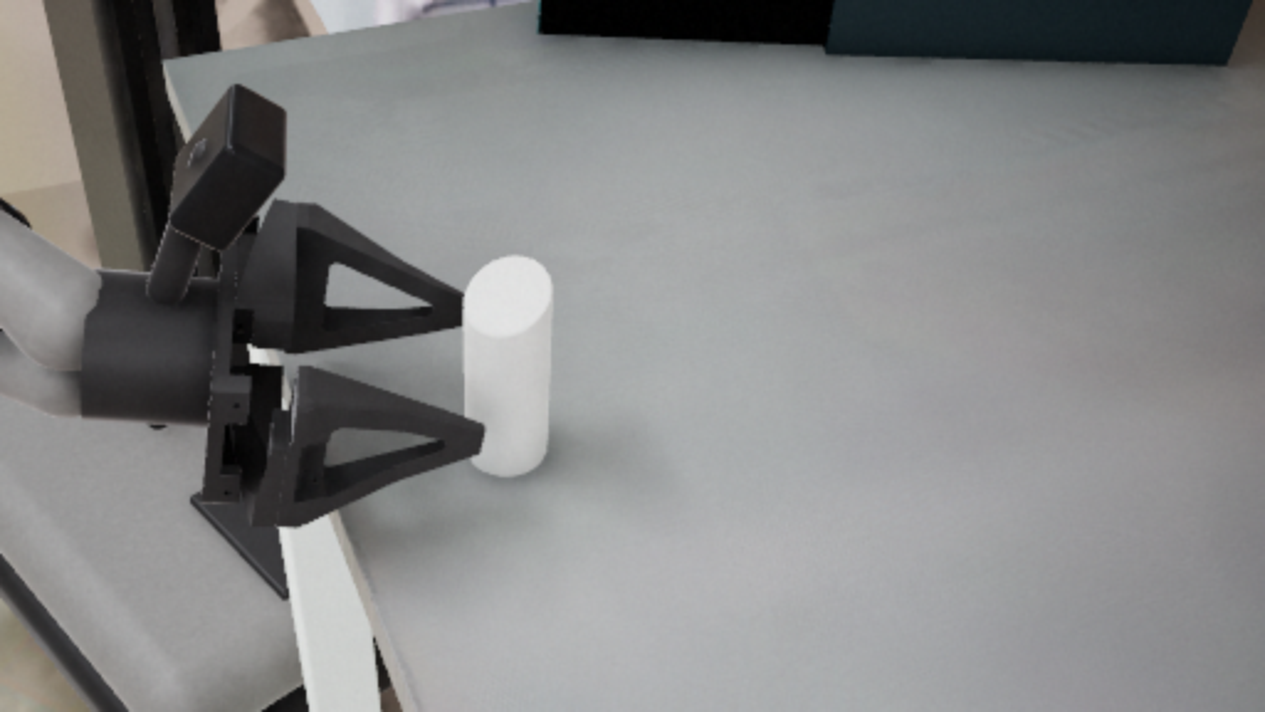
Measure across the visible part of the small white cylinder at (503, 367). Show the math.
Actual size: about 3.4 cm
Endpoints: (464, 367), (550, 367)
Size in the image = 550 - 464 = 86 px
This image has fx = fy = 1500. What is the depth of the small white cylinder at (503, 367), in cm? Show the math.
Distance from the camera = focal length * actual size / size in the image = 1500 * 3.4 / 86 = 59.3 cm
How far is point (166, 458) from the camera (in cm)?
136.9
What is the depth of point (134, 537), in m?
1.298
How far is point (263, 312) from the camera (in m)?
0.550
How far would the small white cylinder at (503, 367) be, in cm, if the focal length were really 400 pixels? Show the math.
Distance from the camera = focal length * actual size / size in the image = 400 * 3.4 / 86 = 15.8 cm
